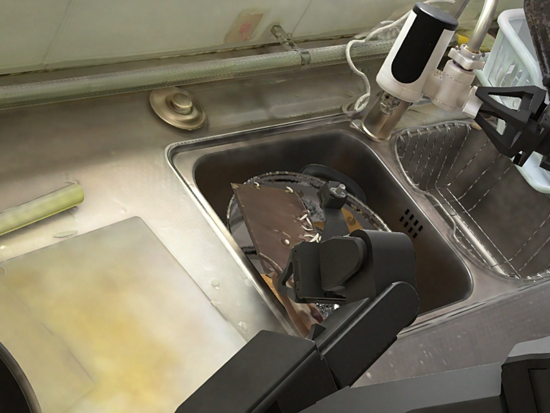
Prompt: What's the camera's distance to the metal drain stopper disc @ x=184, y=117? (in cm) Roughly is fine.
Response: 180

Prompt: Say the depth of the wire drainer basket @ x=474, y=124. (in cm) Roughly is fine.
Response: 214

Prompt: Does the gap between the lens and the tap @ x=406, y=74 exceed 80 centimeters? Return a boolean.
Response: true

Prompt: Does the spot at x=521, y=381 or the spot at x=408, y=142 sit farther from the camera?
Response: spot at x=408, y=142

Prompt: Determine the distance from the wire drainer basket @ x=474, y=124 to the spot at x=391, y=156. (in cm) Roughly is fine.
Response: 22

Prompt: The green onion @ x=55, y=204 nearer to the lens than the spot at x=391, y=156? Return a boolean.
Response: true

Prompt: Give the depth of the spot at x=182, y=316 relative to the camera. (in cm) Roughly is fine.
Response: 155

Prompt: Estimate the distance from the camera to the spot at x=482, y=253. (in cm) Roughly is fine.
Response: 221

